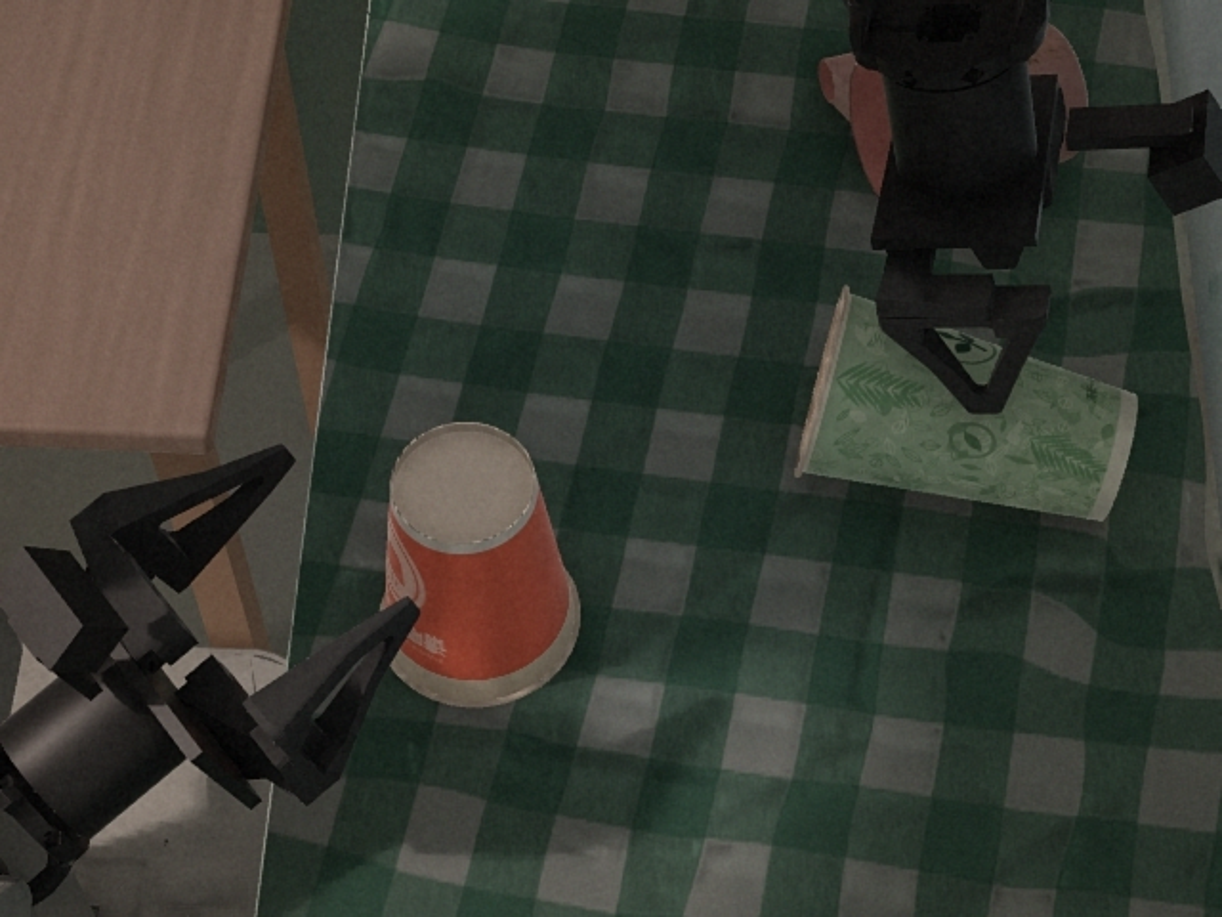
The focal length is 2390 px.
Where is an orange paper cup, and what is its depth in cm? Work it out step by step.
Location: (495, 597)
Endpoints: (385, 564), (563, 564)
Apparent size = 563 - 385 = 178 px
Real size: about 7.7 cm
Distance = focal length * real size / apparent size = 2390 * 7.7 / 178 = 103.4 cm
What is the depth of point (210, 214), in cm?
145.1
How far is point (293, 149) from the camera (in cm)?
170.8
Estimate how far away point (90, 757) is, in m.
0.91
